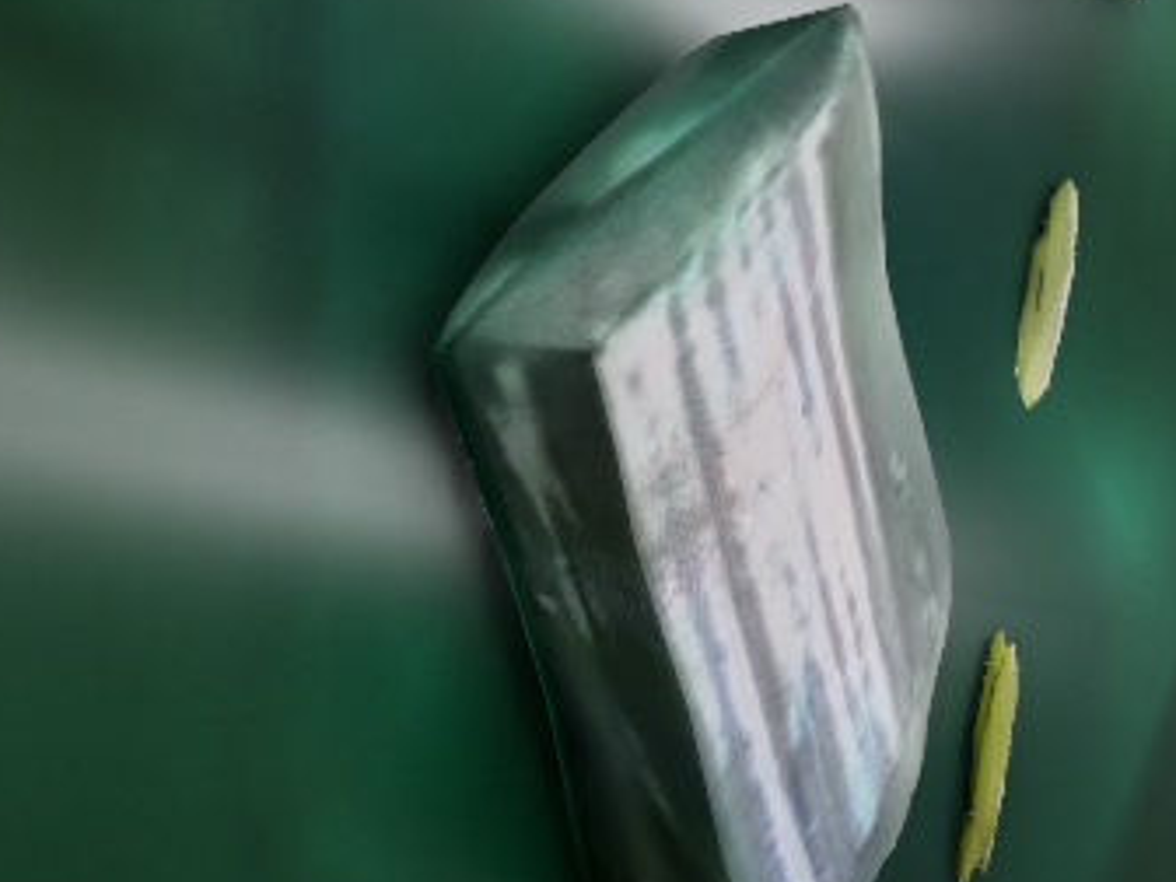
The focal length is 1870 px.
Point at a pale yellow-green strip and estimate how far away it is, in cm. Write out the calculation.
Location: (1037, 327)
Opposite edges: (1027, 409), (1067, 178)
Apparent span = √((1067 − 1027)² + (409 − 178)²) = 234 px
Real span ≈ 8.6 cm
Distance from the camera = focal length × real span / apparent span = 1870 × 8.6 / 234 = 68.7 cm
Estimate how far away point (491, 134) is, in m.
0.39
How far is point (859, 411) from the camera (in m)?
0.45
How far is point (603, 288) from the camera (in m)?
0.35
